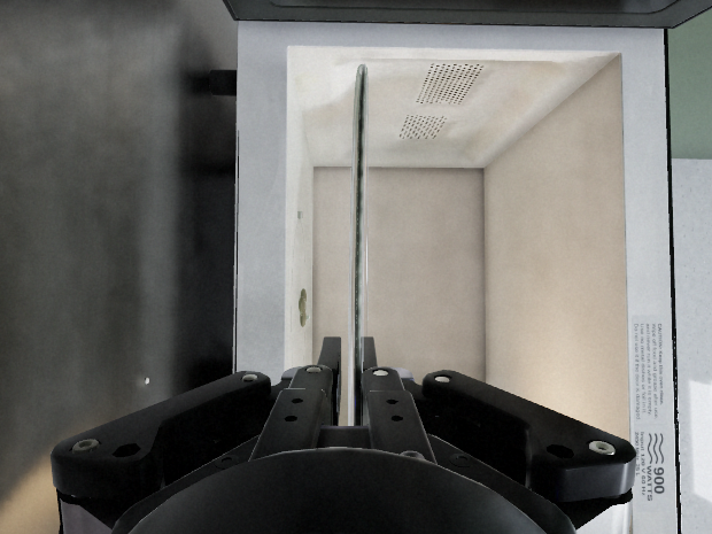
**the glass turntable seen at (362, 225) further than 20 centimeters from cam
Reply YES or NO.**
NO.

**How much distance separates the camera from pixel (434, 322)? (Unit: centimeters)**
Depth: 56.0 centimeters.

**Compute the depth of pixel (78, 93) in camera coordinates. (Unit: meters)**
Estimated at 0.153 meters.

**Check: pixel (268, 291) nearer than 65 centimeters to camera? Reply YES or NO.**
YES.

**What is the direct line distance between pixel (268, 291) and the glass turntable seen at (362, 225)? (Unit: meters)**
Best guess: 0.131 meters.

